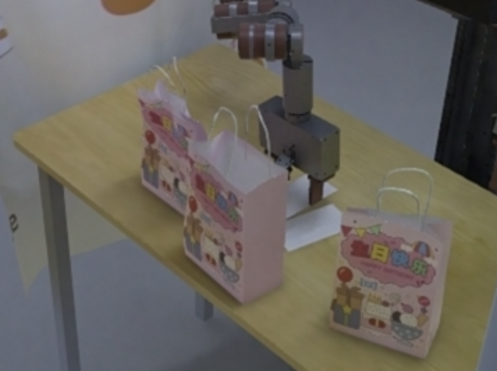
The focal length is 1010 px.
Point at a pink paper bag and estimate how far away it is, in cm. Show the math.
Position in the image: (170, 142)
Edge pixels: (169, 65), (177, 210)
Apparent size = sqrt((177 - 169)^2 + (210 - 65)^2) = 145 px
True size ≈ 25.4 cm
Depth = focal length * true size / apparent size = 1010 * 25.4 / 145 = 176.9 cm
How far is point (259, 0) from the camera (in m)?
1.835
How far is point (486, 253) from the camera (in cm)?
165.7
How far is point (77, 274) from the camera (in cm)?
272.3
